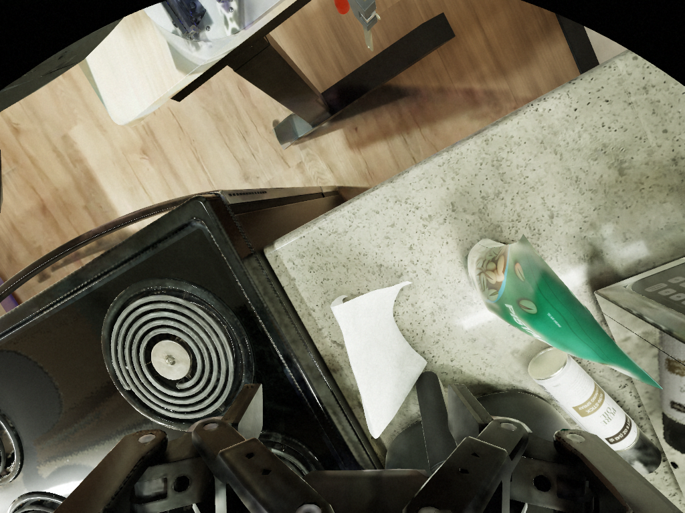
is the spot at [401, 189] closer than 60 centimeters to the camera
(Y/N)
=> Y.
For the green nut bag @ [554, 308] and the white wipe @ [368, 339], whose distance to the camera is larger?
=> white wipe
Find the difference in distance from the camera, the spot at [259, 132] versus the spot at [649, 292]. I need it in centimeters. Round it.
=> 98
I need the actual distance from the white wipe @ [368, 339] to the green nut bag @ [554, 308], not the on-screen one. I need it in centimeters. Round it.
=> 19
